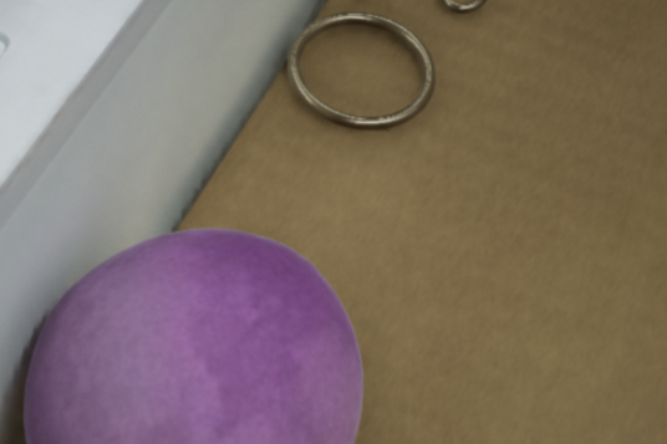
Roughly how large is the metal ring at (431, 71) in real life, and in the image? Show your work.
Actual size: about 3.5 cm
Edge pixels: (287, 71), (435, 71)
Size in pixels = 435 - 287 = 148 px
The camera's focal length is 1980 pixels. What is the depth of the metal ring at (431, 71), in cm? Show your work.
Distance from the camera = focal length * actual size / size in pixels = 1980 * 3.5 / 148 = 46.8 cm
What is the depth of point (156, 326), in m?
0.35
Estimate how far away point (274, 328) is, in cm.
35.3
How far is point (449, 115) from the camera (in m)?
0.46
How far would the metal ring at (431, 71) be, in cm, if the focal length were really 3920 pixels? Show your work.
Distance from the camera = focal length * actual size / size in pixels = 3920 * 3.5 / 148 = 92.7 cm
